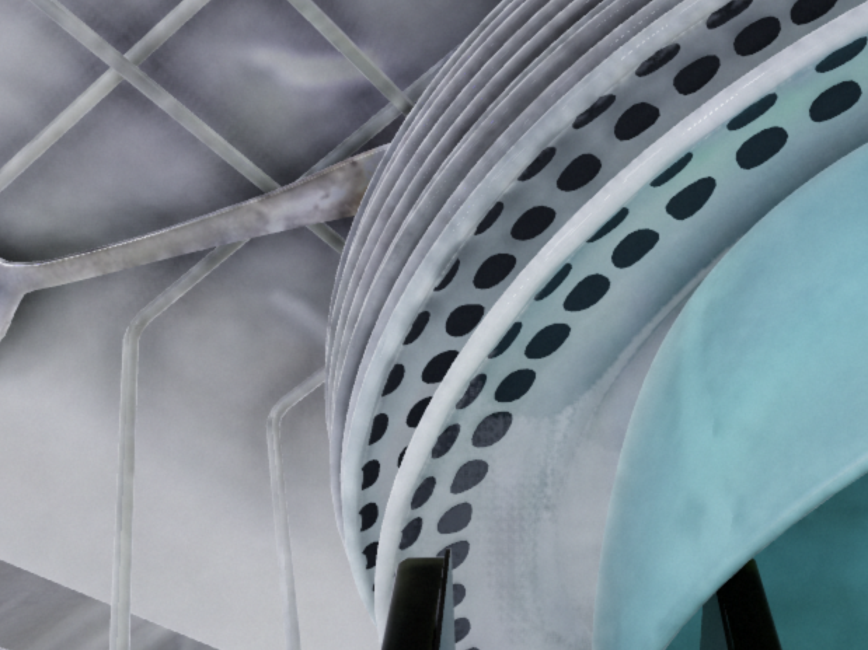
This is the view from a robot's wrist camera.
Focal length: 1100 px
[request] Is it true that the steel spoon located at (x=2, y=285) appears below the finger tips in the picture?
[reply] No.
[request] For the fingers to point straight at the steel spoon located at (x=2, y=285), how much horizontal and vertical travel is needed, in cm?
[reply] 12.5cm left; 1.6cm up.
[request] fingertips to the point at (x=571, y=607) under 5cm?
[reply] No.
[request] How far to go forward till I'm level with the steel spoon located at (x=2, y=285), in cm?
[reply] 9.1cm.
